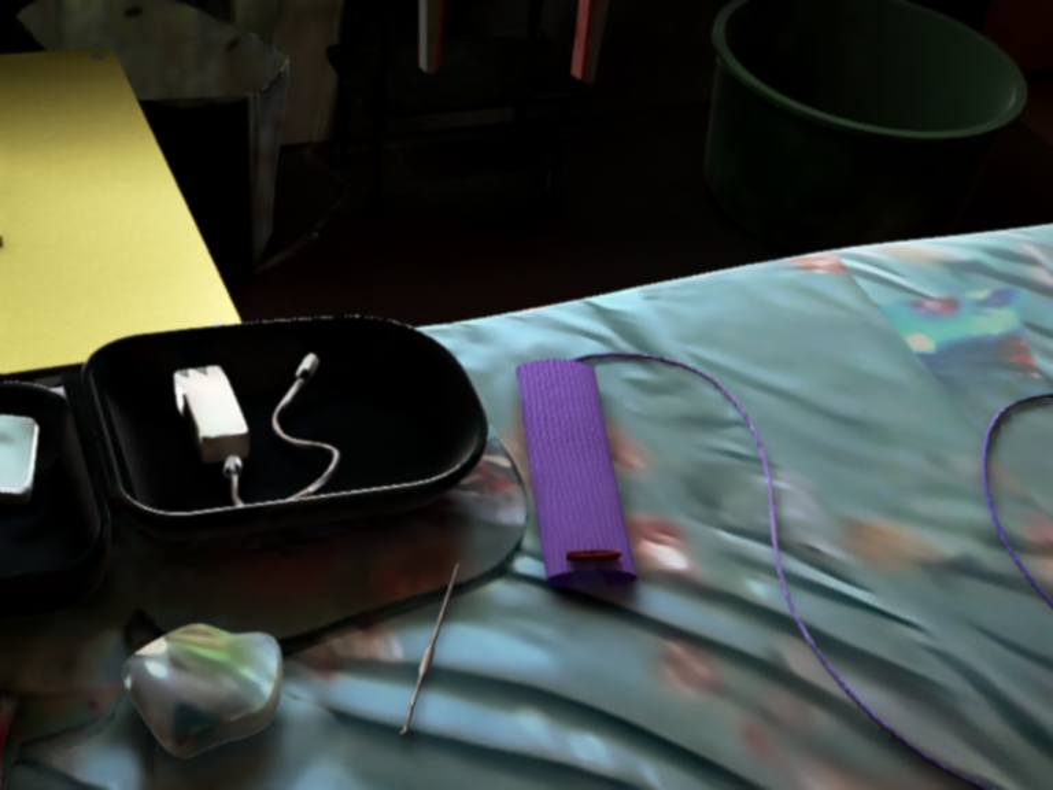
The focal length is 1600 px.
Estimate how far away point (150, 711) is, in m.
0.852
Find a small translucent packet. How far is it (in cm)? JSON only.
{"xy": [185, 709], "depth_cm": 84.9}
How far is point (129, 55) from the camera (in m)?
1.873
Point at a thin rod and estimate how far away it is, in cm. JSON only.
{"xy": [428, 656], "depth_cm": 92.6}
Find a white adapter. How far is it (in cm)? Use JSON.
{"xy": [195, 398], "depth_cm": 103.1}
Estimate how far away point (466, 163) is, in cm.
209.6
